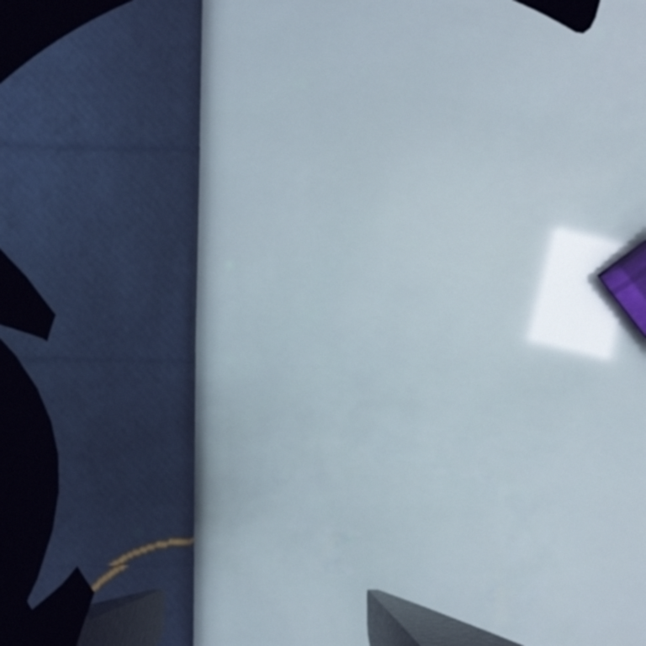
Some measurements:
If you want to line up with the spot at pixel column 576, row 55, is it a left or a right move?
The spot at pixel column 576, row 55? right.
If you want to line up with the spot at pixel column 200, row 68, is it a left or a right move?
The spot at pixel column 200, row 68? left.
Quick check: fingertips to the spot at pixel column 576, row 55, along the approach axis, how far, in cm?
5.9 centimeters forward.
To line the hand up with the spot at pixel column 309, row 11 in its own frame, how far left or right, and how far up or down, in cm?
Shift 0.8 centimeters right and 20.3 centimeters up.
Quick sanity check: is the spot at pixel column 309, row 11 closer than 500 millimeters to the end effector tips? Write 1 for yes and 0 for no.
1
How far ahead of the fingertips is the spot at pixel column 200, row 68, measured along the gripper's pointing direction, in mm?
55 millimeters along the approach axis.
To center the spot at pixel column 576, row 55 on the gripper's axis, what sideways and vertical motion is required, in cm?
Go 11.7 centimeters right and 18.5 centimeters up.
